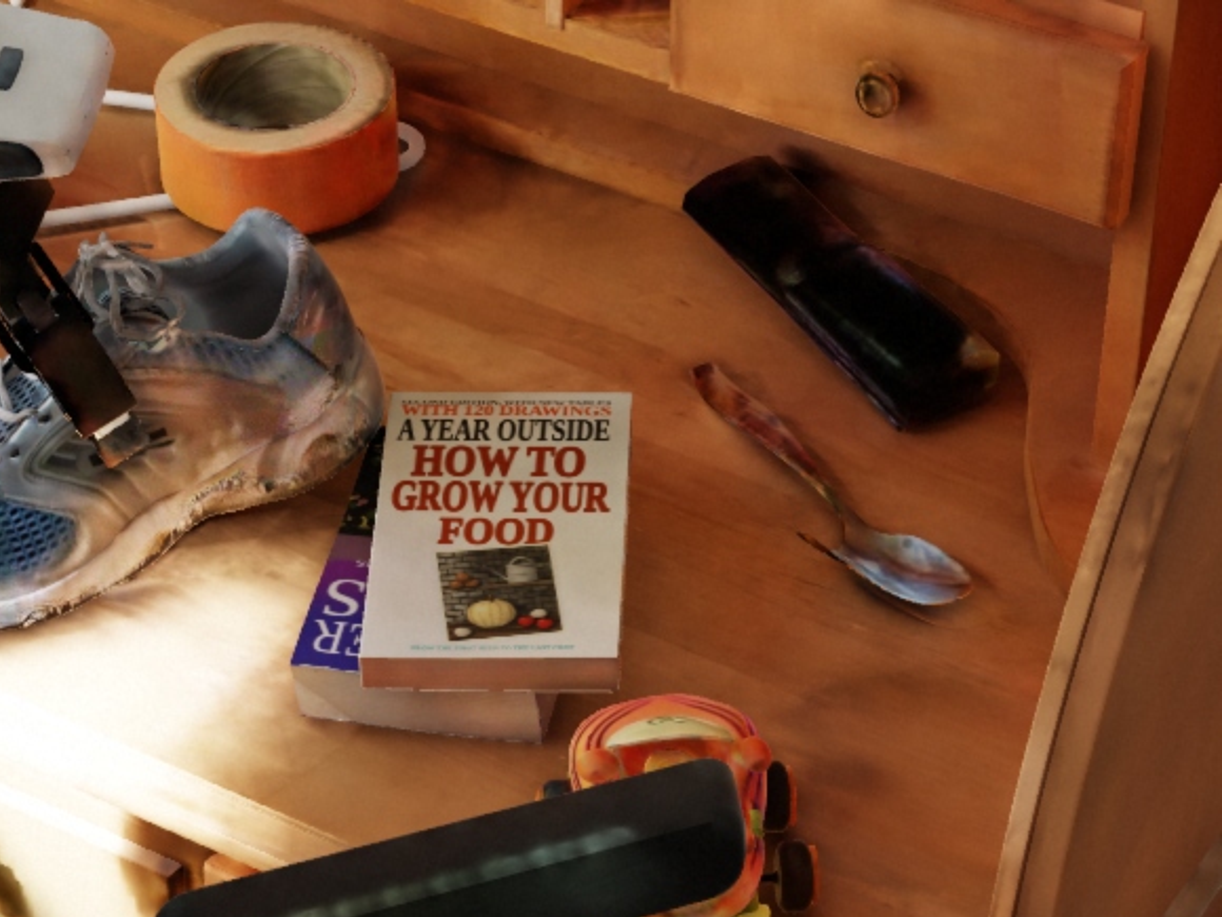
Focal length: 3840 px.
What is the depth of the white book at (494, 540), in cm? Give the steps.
Actual span: about 10.6 cm
Opposite edges: (372, 536), (625, 545)
Span in pixels = sqrt((625 - 372)^2 + (545 - 536)^2) = 253 px
Distance = focal length * actual span / span in pixels = 3840 * 10.6 / 253 = 160.9 cm
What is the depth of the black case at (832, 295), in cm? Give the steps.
Actual span: about 5.3 cm
Opposite edges: (800, 328), (880, 248)
Span in pixels = sqrt((880 - 800)^2 + (328 - 248)^2) = 113 px
Distance = focal length * actual span / span in pixels = 3840 * 5.3 / 113 = 180.1 cm
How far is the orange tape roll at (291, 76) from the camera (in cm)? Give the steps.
Actual span: about 11.5 cm
Opposite edges: (158, 134), (397, 121)
Span in pixels = sqrt((397 - 158)^2 + (134 - 121)^2) = 239 px
Distance = focal length * actual span / span in pixels = 3840 * 11.5 / 239 = 184.8 cm
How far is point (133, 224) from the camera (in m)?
1.86
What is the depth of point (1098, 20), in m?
1.54
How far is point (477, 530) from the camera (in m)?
1.60
